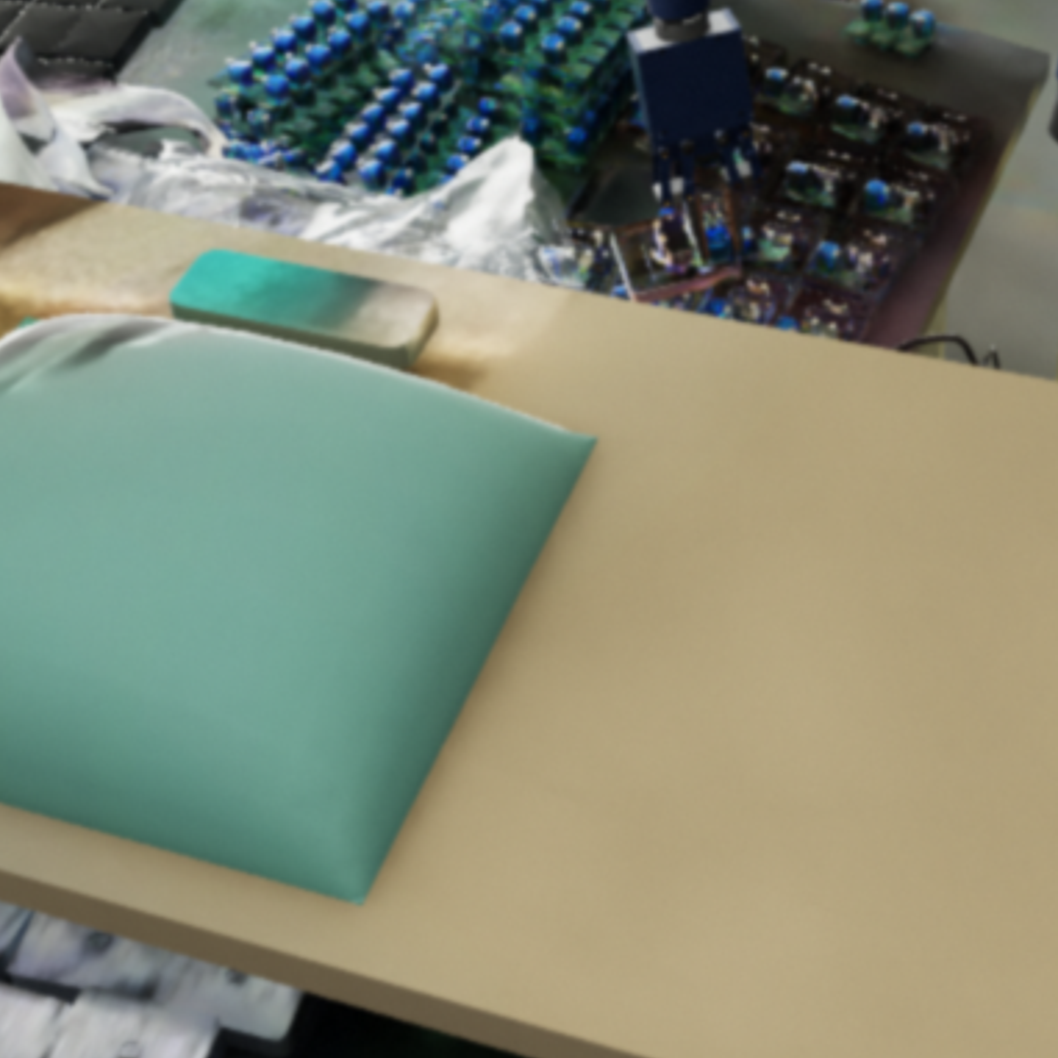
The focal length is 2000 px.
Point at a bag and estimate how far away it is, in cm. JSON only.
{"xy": [223, 690], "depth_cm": 87.3}
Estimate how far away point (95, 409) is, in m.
0.965
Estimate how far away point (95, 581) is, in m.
0.894
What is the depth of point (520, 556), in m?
1.006
